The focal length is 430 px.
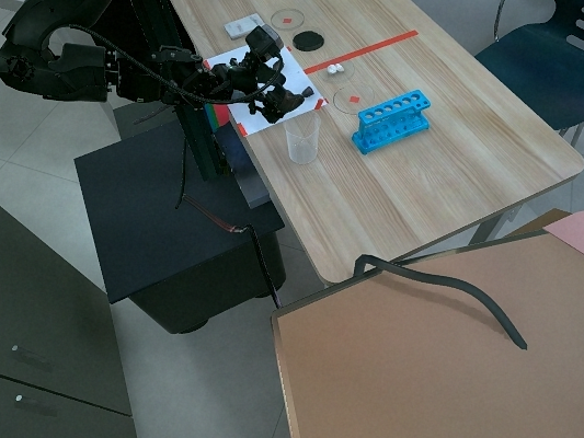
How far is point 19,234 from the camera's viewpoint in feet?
3.582

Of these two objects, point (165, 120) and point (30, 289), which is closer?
point (30, 289)

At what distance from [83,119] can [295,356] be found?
1.893m

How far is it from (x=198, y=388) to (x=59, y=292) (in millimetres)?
538

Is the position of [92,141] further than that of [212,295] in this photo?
Yes

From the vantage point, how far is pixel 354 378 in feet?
2.189

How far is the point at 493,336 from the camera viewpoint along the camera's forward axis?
0.684 m

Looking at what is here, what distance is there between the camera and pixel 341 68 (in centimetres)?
104.8

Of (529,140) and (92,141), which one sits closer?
(529,140)

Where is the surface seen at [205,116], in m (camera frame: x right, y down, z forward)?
(-0.205, -0.243, 1.015)

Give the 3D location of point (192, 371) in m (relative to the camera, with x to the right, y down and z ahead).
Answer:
(-0.335, 0.515, 1.444)

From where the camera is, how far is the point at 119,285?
1.047 m

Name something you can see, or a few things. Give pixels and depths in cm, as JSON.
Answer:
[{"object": "blue test tube rack", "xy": [409, 122], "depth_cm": 93.5}, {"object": "empty clear petri dish", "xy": [347, 103], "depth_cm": 99.8}]

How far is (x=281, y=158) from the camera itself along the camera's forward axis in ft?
3.053

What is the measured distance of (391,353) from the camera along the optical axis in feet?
2.240

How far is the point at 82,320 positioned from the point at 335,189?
2.885 feet

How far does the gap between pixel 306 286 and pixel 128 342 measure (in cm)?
65.8

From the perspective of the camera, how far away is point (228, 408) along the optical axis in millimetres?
1374
